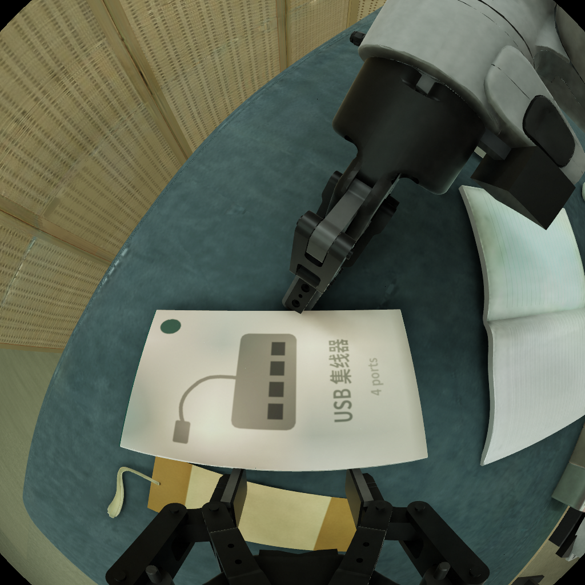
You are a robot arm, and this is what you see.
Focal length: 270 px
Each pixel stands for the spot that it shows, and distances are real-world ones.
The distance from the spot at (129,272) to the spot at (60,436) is 0.21 m.
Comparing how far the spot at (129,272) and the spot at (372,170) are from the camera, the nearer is the spot at (372,170).
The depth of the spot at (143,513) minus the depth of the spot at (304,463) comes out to 0.05 m.
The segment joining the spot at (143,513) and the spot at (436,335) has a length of 0.34 m.
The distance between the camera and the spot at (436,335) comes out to 0.21 m.
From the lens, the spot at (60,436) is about 0.19 m away.
